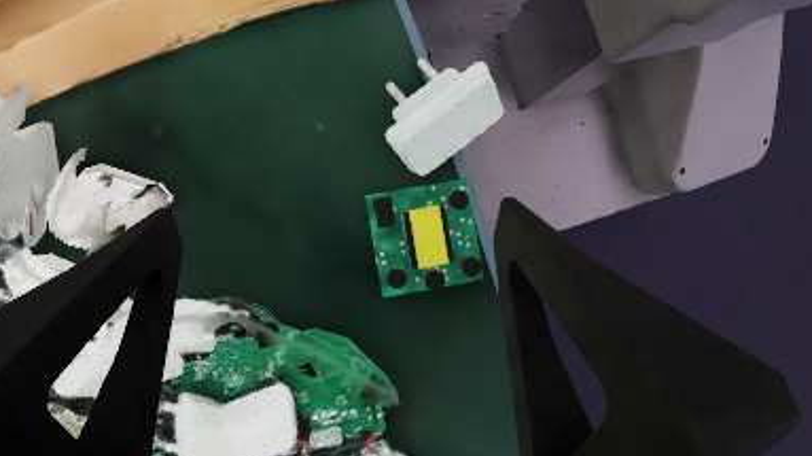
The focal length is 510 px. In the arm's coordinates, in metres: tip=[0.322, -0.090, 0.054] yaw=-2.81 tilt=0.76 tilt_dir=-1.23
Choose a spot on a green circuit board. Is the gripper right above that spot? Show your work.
Green circuit board: at (425, 234)
Where the gripper would land: (348, 222)
Gap right in the image ≈ 0.032 m
Gap up in the image ≈ -0.005 m
Image right, in the arm's axes = (cos(yaw), sin(yaw)) = (cos(-2.81), sin(-2.81)) = (-0.946, -0.326)
Image up, in the arm's axes = (-sin(yaw), cos(yaw)) = (0.326, -0.946)
Move = gap right × image right + gap up × image up = 0.032 × (-0.946, -0.326) + (-0.005) × (0.326, -0.946) = (-0.032, -0.006) m
New position = tip + move = (0.322, -0.090) + (-0.032, -0.006) = (0.290, -0.096) m
Distance to move = √((-0.032)² + (-0.006)²) = 0.033 m
Lined up (within 0.02 m)? 0.033 ≥ 0.02, so no
